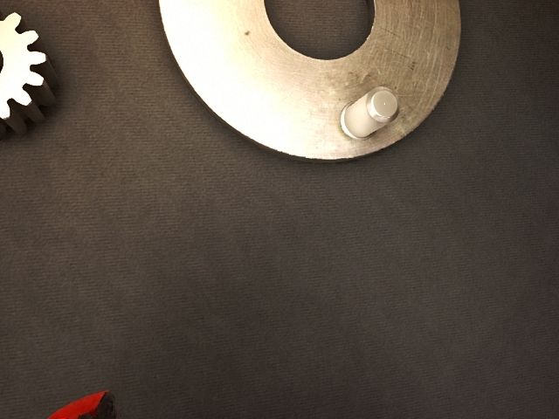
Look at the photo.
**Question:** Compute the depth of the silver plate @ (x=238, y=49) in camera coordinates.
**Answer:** Close to 8.4 inches.

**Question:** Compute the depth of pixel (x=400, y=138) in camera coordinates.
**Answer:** Close to 9.0 inches.

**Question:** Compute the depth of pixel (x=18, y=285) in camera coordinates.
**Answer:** Close to 7.6 inches.

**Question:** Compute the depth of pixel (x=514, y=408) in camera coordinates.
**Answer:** Close to 9.4 inches.

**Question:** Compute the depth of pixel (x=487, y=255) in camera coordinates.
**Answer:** Close to 9.5 inches.

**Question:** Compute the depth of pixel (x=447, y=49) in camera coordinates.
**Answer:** Close to 9.4 inches.

